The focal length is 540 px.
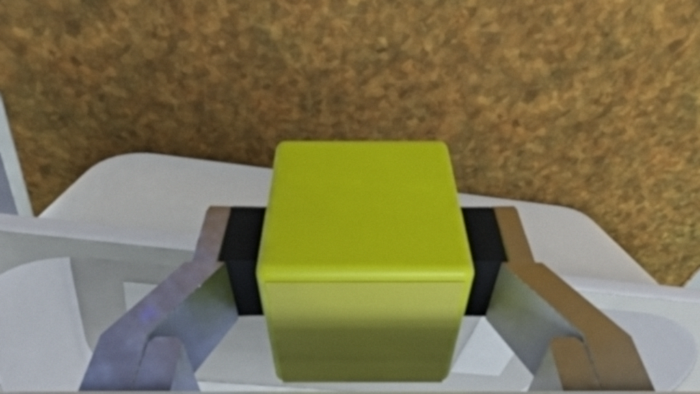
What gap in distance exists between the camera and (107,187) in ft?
0.879

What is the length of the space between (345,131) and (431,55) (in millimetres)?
64

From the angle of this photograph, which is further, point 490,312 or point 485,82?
point 485,82

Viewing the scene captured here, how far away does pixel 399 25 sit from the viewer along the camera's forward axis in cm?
26.9

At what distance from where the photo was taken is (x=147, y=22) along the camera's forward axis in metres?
0.263

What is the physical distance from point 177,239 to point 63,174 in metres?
0.140

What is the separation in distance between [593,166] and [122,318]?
0.309 meters

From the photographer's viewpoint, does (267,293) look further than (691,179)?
No

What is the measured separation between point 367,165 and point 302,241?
0.91 inches

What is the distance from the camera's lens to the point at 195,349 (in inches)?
3.99

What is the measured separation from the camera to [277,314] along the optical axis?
93 mm

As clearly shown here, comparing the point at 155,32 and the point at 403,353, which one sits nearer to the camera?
the point at 403,353

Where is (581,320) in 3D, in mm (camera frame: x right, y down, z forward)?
(38, 21, 89)

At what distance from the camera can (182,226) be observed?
246 millimetres

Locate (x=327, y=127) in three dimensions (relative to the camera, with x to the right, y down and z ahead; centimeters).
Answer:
(-1.3, -4.0, 30.6)

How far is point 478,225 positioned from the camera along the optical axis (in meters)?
0.107

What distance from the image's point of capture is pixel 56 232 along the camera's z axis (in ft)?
0.711
